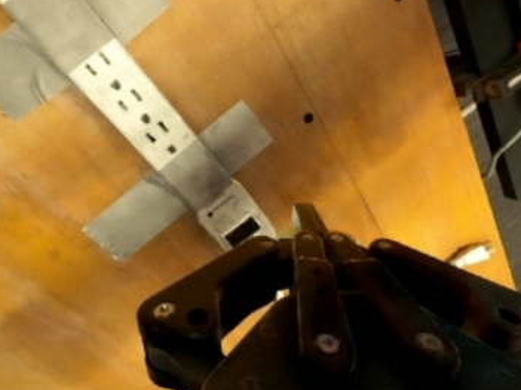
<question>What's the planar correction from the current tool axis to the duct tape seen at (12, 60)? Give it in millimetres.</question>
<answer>199 millimetres left and 83 millimetres up</answer>
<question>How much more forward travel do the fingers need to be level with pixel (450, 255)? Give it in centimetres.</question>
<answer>~16.1 centimetres</answer>
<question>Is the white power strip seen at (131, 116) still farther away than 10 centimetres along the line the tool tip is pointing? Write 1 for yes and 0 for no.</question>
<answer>0</answer>
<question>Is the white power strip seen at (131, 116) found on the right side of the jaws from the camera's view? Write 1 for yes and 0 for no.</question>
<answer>0</answer>
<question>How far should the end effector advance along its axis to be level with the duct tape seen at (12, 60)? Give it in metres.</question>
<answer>~0.103 metres</answer>
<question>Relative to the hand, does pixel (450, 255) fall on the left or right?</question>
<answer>Right</answer>
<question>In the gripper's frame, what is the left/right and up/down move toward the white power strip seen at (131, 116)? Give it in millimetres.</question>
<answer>116 millimetres left and 46 millimetres up</answer>
